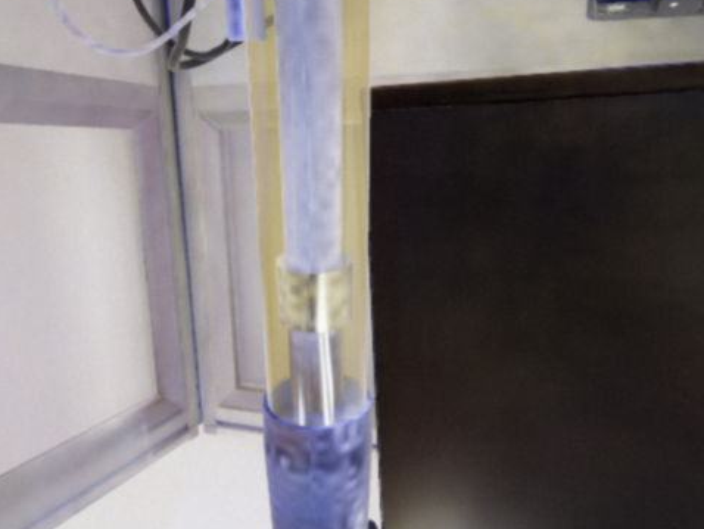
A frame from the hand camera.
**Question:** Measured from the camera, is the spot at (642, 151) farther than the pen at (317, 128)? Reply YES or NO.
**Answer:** YES

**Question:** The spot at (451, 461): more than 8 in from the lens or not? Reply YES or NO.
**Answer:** YES

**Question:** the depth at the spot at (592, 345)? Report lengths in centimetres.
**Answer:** roughly 35 cm

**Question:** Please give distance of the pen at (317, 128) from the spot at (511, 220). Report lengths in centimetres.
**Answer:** roughly 32 cm

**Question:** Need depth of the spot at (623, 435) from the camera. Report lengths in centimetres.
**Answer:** roughly 36 cm

